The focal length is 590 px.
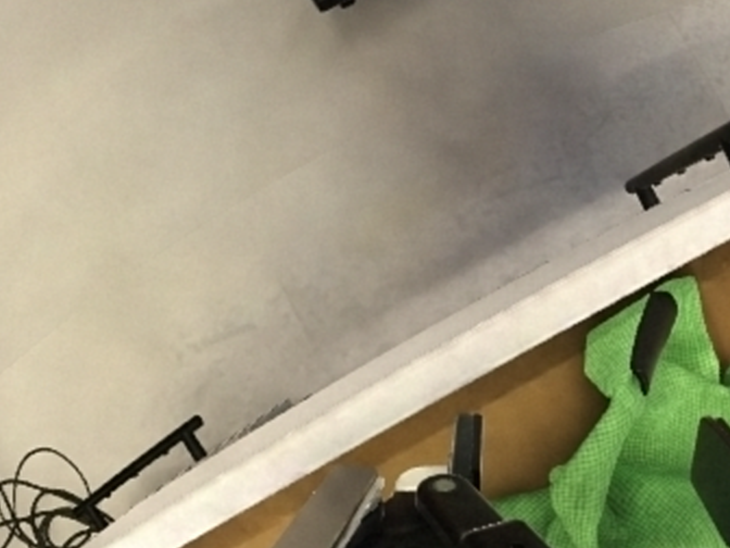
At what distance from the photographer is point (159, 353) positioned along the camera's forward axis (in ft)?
2.467

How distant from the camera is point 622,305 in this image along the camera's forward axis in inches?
8.20

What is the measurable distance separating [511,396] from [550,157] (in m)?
0.541

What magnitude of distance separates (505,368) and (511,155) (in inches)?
20.96

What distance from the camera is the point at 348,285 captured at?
72.0 cm

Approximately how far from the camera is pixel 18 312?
2.588 ft

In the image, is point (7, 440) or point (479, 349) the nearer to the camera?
point (479, 349)

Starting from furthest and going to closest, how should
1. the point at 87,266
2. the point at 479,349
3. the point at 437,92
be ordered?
the point at 87,266 > the point at 437,92 > the point at 479,349

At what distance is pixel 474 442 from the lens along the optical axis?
137mm

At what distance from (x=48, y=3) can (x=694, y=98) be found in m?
0.952

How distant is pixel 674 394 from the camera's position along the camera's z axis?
0.187 metres

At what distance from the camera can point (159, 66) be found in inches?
30.26

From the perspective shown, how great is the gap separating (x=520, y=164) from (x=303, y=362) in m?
0.355

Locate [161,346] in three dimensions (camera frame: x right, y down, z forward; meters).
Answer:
(-0.269, 0.085, 0.752)

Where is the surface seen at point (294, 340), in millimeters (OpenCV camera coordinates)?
(-87, 79, 727)

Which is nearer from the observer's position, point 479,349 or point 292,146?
point 479,349

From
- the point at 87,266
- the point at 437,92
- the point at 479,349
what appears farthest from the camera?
the point at 87,266

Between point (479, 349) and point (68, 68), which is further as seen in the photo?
point (68, 68)

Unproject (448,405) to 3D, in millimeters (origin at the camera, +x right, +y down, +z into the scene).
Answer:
(31, 49, 215)

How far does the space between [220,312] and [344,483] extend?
65.5 cm

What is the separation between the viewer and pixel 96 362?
0.766 m

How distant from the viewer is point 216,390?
73.9 centimetres

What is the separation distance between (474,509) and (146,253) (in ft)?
2.393
